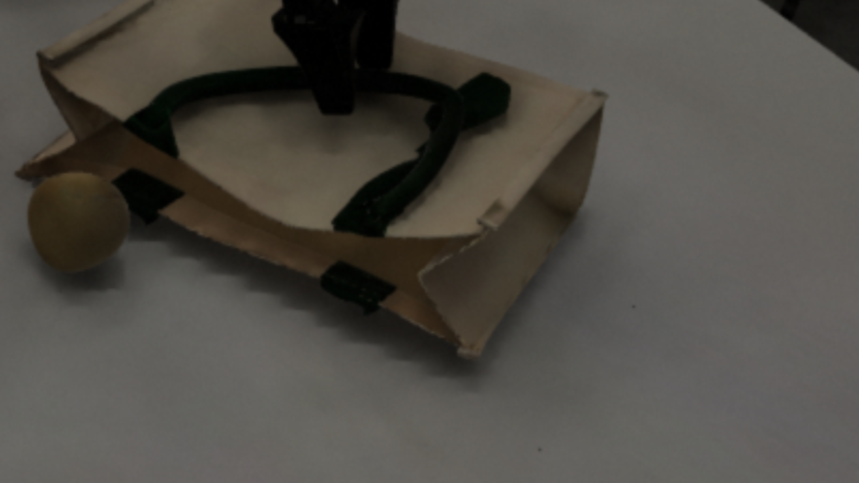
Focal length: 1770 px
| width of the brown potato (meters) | 0.060 |
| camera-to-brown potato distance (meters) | 0.998 |
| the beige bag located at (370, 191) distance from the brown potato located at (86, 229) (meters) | 0.174 |
